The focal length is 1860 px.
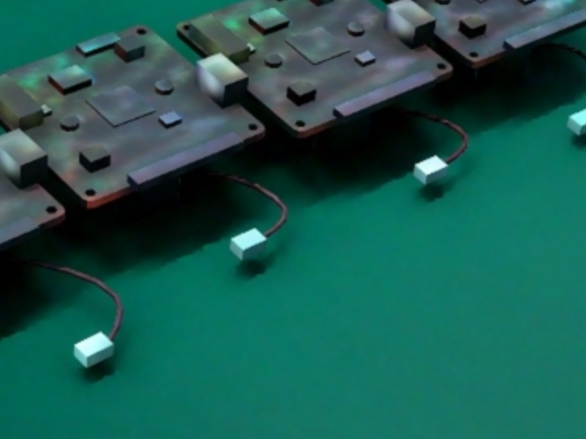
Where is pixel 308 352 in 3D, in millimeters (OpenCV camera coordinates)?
(3, 22, 309)

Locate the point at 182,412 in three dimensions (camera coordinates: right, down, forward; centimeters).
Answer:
(-1.7, 3.1, 29.6)

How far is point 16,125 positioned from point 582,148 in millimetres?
111

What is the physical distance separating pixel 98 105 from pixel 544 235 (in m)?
0.084

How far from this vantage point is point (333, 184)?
13.50 inches

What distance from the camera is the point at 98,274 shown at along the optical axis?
31.8 cm

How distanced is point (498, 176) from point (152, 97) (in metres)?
0.067

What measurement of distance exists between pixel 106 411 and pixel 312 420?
0.107ft

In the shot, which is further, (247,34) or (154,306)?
(247,34)

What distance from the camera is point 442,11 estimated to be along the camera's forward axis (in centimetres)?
36.2

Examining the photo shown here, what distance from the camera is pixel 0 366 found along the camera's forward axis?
0.300m

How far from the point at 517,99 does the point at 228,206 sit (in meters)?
0.069

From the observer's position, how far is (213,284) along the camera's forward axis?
319mm

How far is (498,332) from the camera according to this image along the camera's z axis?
317mm

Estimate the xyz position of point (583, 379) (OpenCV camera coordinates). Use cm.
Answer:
(4.9, 2.7, 31.1)

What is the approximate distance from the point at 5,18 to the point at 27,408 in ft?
0.349

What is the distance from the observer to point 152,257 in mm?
323

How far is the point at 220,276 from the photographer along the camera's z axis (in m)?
0.321

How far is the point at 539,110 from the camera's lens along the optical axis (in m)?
0.367
